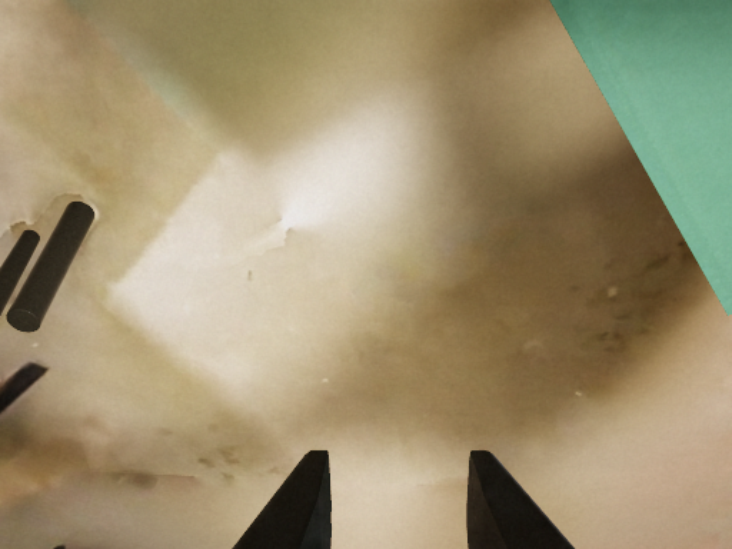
point <694, 59> distance to camera: 0.27 m
point <686, 136> depth from viewpoint: 0.29 m
point <712, 40> range from camera: 0.27 m
depth to point <649, 69>: 0.27 m
point <565, 17> vs point <59, 236> farther: point <59, 236>
point <728, 205> z-depth: 0.31 m
